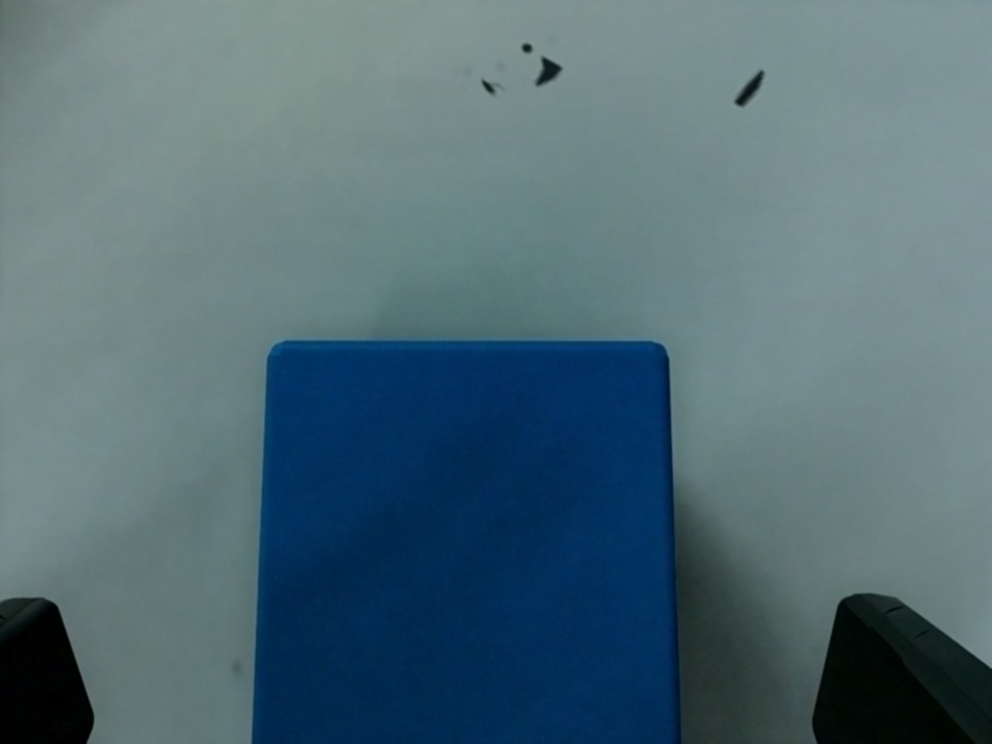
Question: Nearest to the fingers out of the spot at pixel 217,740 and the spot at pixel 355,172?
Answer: The spot at pixel 217,740.

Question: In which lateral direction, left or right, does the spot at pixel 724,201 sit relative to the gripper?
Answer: Right.

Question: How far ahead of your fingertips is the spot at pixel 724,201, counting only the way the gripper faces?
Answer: About 3.1 inches.

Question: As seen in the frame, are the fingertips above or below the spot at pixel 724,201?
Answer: Below.

